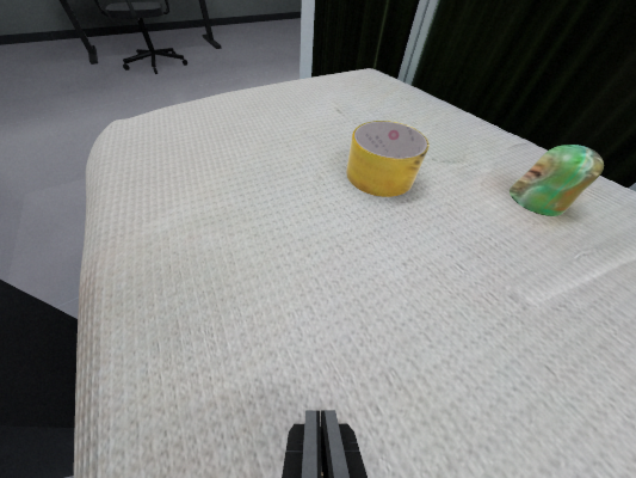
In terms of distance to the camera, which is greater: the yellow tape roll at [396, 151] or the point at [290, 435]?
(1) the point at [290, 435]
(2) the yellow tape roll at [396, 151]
(2) the yellow tape roll at [396, 151]
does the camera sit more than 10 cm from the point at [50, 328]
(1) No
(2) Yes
(2) Yes
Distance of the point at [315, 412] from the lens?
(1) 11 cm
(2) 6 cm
(1) 11 cm
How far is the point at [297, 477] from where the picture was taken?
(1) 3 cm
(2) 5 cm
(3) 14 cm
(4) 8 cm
(4) 8 cm
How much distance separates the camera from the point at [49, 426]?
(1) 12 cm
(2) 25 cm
(2) 25 cm
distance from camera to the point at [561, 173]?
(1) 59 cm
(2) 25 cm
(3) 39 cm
(2) 25 cm
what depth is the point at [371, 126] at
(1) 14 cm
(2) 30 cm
(2) 30 cm
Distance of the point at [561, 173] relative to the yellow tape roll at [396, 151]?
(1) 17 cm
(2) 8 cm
(1) 17 cm
